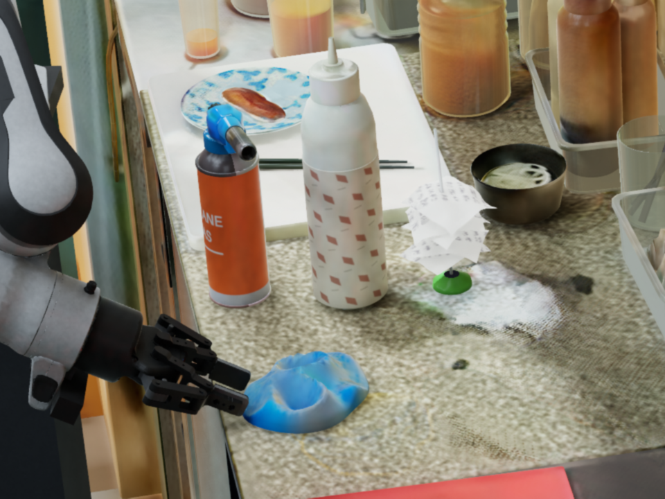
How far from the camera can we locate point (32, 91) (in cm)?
299.8

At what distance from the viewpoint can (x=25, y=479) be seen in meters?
3.853

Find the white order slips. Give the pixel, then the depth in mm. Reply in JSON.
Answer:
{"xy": [454, 237], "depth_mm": 3230}

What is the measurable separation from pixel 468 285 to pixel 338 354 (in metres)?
0.207

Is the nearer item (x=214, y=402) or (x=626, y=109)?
(x=214, y=402)

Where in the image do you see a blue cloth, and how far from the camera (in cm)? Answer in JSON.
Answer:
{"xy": [298, 400], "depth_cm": 309.7}

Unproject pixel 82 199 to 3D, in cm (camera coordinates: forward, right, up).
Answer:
(298.1, -23.6, 4.7)

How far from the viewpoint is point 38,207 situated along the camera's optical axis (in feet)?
9.702

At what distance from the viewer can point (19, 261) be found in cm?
304.7

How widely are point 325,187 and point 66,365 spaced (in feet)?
1.108

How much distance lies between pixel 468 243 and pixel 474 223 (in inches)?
1.16

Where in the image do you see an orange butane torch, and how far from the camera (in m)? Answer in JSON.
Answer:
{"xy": [230, 277], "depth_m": 3.273}

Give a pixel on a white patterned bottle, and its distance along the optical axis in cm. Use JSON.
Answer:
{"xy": [339, 166], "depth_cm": 318.3}

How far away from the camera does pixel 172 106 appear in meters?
3.659

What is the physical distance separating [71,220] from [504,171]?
630 mm

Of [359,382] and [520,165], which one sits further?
[520,165]

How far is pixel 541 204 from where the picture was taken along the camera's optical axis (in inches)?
133.27

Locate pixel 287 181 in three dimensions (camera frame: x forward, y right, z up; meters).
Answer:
(3.484, -0.050, 0.075)

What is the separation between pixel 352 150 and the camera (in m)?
3.177

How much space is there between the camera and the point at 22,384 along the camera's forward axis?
378.4cm
